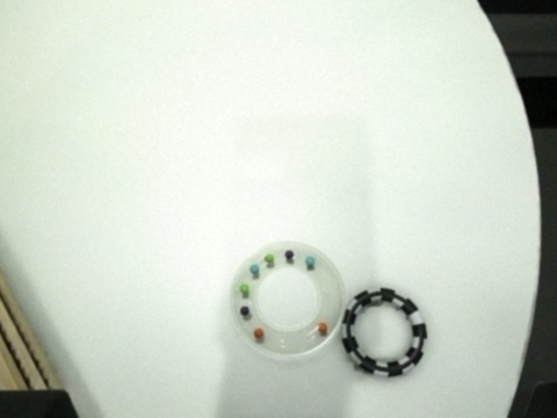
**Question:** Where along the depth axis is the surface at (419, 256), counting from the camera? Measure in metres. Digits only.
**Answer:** 0.32

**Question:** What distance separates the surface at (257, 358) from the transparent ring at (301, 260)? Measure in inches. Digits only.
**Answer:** 3

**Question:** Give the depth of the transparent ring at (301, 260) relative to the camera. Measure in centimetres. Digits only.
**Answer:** 29

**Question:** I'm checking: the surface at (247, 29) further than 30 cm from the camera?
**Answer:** yes

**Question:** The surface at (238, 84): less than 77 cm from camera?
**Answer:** yes

